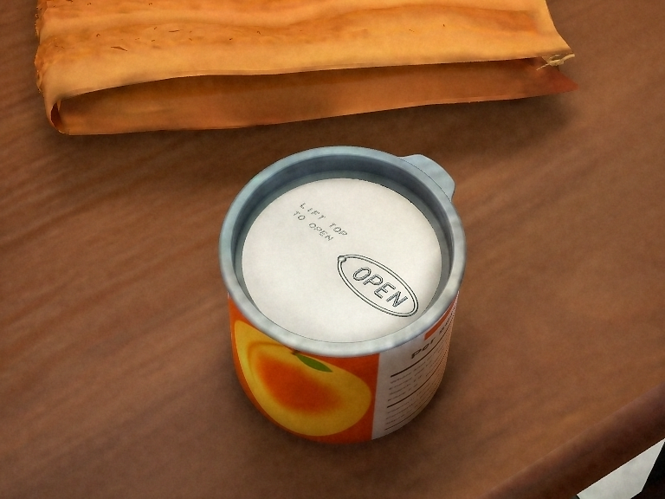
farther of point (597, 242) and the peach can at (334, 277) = Point (597, 242)
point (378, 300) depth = 37.3 cm
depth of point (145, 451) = 40.4 cm
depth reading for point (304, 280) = 37.6 cm
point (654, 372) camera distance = 41.9 cm
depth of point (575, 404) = 41.3 cm
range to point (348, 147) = 39.1 cm
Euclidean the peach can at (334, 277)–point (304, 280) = 0.8 cm
